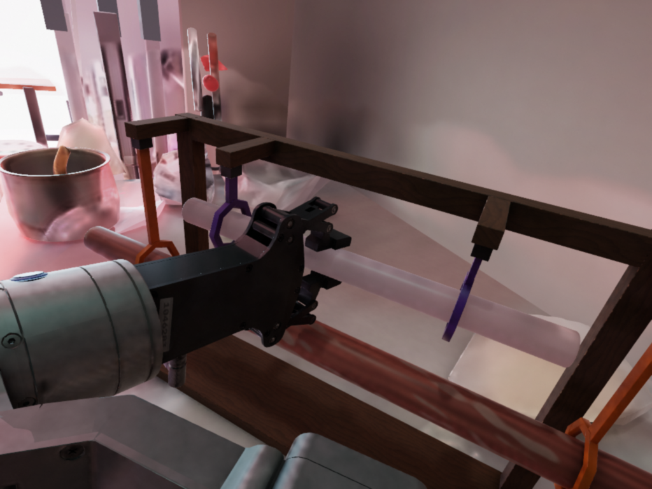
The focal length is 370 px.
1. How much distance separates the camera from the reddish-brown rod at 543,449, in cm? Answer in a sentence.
The depth of the reddish-brown rod at 543,449 is 23.2 centimeters.
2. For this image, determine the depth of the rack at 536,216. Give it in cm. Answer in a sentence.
Relative to the camera, the rack at 536,216 sits at a depth of 23.5 centimeters.
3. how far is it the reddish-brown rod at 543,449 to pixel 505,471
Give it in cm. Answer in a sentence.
Taking depth into account, the reddish-brown rod at 543,449 and pixel 505,471 are 13.7 centimeters apart.
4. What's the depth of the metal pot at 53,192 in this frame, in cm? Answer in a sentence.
The camera depth at the metal pot at 53,192 is 59.0 centimeters.
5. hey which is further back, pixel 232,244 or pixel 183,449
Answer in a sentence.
Of pixel 232,244 and pixel 183,449, the camera is farther from pixel 232,244.
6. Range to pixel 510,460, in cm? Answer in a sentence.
Looking through the camera, pixel 510,460 is about 24.3 centimeters away.
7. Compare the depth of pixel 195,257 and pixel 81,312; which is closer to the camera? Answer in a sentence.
The nearer to the camera, of pixel 195,257 and pixel 81,312, is pixel 81,312.
